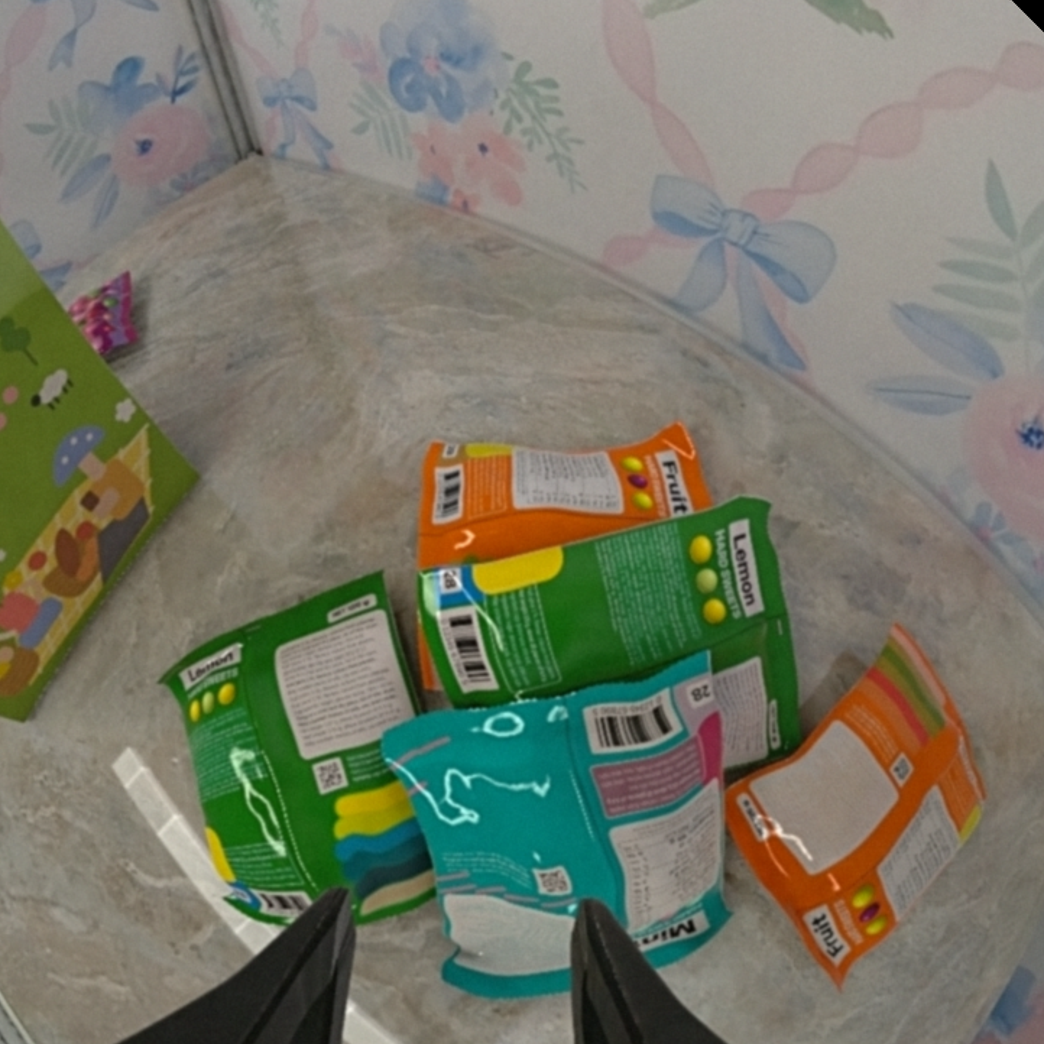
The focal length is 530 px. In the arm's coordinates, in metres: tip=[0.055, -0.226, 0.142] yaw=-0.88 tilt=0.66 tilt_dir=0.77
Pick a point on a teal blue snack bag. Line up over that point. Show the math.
Teal blue snack bag: at (548, 794)
Spot straight below the gripper: (485, 853)
Error right in the image ≈ 0.021 m
Error up in the image ≈ 0.024 m
Image right, in the arm's axes = (cos(yaw), sin(yaw)) = (cos(-0.88), sin(-0.88)) = (0.637, -0.771)
Image up, in the arm's axes = (-sin(yaw), cos(yaw)) = (0.771, 0.637)
Move = error right × image right + error up × image up = 0.021 × (0.637, -0.771) + 0.024 × (0.771, 0.637) = (0.032, -0.001) m
Goal = tip + move = (0.055, -0.226) + (0.032, -0.001) = (0.087, -0.227) m
Distance to move = √(0.032² + (-0.001)²) = 0.032 m
Lined up before the move (within 0.02 m)? 0.032 ≥ 0.02, so no
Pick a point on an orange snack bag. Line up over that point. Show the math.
Orange snack bag: at (871, 783)
Spot straight below the gripper: (485, 853)
Error right in the image ≈ 0.175 m
Error up in the image ≈ 0.019 m
Image right, in the arm's axes = (cos(yaw), sin(yaw)) = (cos(-0.88), sin(-0.88)) = (0.637, -0.771)
Image up, in the arm's axes = (-sin(yaw), cos(yaw)) = (0.771, 0.637)
Move = error right × image right + error up × image up = 0.175 × (0.637, -0.771) + 0.019 × (0.771, 0.637) = (0.126, -0.123) m
Goal = tip + move = (0.055, -0.226) + (0.126, -0.123) = (0.181, -0.349) m
Distance to move = √(0.126² + (-0.123)²) = 0.176 m
Lined up before the move (within 0.02 m)? 0.176 ≥ 0.02, so no
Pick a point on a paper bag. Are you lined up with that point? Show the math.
Paper bag: at (16, 495)
Spot straight below the gripper: (485, 853)
Error right in the image ≈ -0.235 m
Error up in the image ≈ 0.124 m
Image right, in the arm's axes = (cos(yaw), sin(yaw)) = (cos(-0.88), sin(-0.88)) = (0.637, -0.771)
Image up, in the arm's axes = (-sin(yaw), cos(yaw)) = (0.771, 0.637)
Move = error right × image right + error up × image up = -0.235 × (0.637, -0.771) + 0.124 × (0.771, 0.637) = (-0.054, 0.260) m
Goal = tip + move = (0.055, -0.226) + (-0.054, 0.260) = (0.001, 0.034) m
Distance to move = √((-0.054)² + 0.260²) = 0.266 m
Lined up (within 0.02 m)? 0.266 ≥ 0.02, so no
